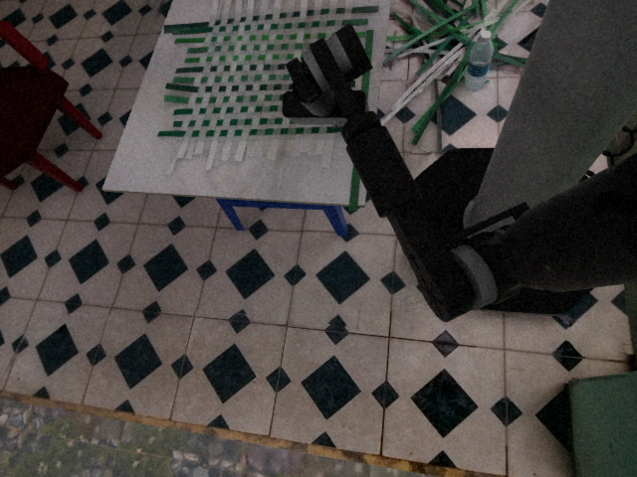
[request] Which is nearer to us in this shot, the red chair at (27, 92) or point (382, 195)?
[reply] Point (382, 195).
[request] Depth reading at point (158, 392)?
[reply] 1.22 m.
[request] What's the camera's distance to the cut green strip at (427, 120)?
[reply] 1.37 m.
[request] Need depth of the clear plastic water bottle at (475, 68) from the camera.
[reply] 1.31 m.
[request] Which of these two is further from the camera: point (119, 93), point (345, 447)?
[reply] Point (119, 93).
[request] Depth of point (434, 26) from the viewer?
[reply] 1.50 m.
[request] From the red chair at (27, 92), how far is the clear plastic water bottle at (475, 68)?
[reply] 1.48 m.
